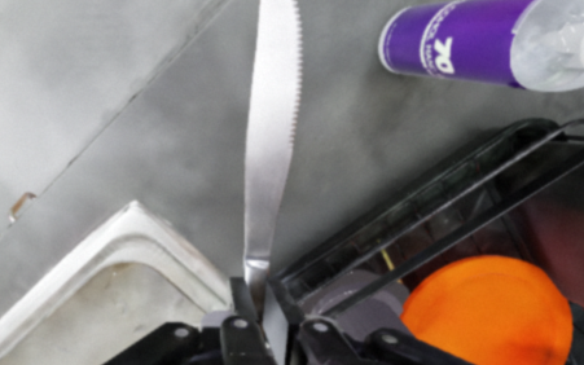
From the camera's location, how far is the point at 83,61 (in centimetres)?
101.5

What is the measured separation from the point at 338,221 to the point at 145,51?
90.1cm

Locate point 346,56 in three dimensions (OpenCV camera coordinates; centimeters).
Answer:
(3.1, -9.5, 35.4)

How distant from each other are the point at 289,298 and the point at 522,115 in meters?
0.344

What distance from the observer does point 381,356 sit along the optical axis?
116 millimetres

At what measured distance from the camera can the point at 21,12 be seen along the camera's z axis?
36.61 inches

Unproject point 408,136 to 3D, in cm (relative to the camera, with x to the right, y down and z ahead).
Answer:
(8.8, -3.3, 39.5)

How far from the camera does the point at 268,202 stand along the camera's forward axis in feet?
0.509

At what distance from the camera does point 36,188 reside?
3.478 feet

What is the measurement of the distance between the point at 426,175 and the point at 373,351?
0.911 ft

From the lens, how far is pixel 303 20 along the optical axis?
334 millimetres

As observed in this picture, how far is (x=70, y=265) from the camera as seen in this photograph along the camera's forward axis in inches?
12.72

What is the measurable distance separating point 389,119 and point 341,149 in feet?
0.146

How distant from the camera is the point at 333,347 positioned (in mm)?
111
